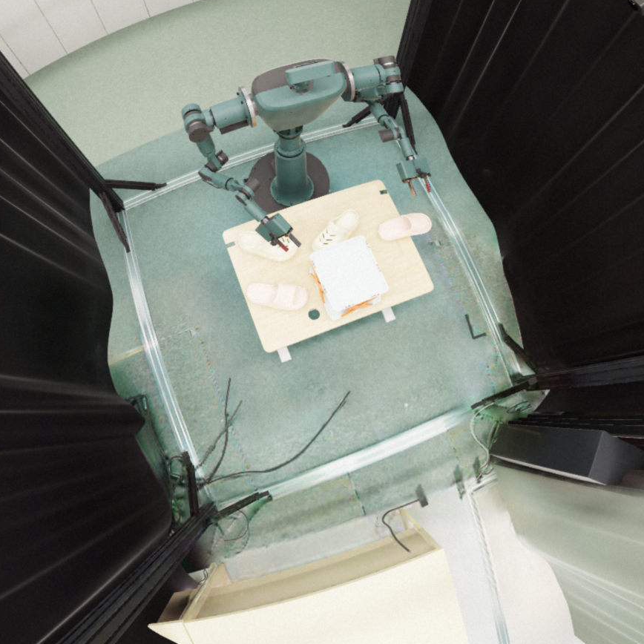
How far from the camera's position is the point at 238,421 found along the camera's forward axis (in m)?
2.206

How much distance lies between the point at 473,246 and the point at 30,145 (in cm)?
279.8

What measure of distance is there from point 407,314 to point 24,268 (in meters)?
2.074

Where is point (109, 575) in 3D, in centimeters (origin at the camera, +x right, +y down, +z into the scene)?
(-84.2, 100.1, 120.1)

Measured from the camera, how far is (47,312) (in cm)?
160.2

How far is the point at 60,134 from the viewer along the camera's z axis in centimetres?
154.9

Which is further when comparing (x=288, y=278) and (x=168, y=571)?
(x=288, y=278)

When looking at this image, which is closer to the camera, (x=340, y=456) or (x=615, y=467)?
(x=615, y=467)

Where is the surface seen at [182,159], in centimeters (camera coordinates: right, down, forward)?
(-96.5, -115.5, 253.8)

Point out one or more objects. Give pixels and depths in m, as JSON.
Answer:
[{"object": "pink slide", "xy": [274, 299], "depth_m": 1.639}]

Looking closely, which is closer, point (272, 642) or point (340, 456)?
point (272, 642)

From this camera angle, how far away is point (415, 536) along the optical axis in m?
1.708

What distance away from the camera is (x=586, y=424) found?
4.950 feet

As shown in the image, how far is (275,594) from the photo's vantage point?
148.3 centimetres

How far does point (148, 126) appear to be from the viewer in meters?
2.595

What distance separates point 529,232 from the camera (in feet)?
6.953

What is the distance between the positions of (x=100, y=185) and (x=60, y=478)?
169.9cm

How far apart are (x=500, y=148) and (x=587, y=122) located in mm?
679
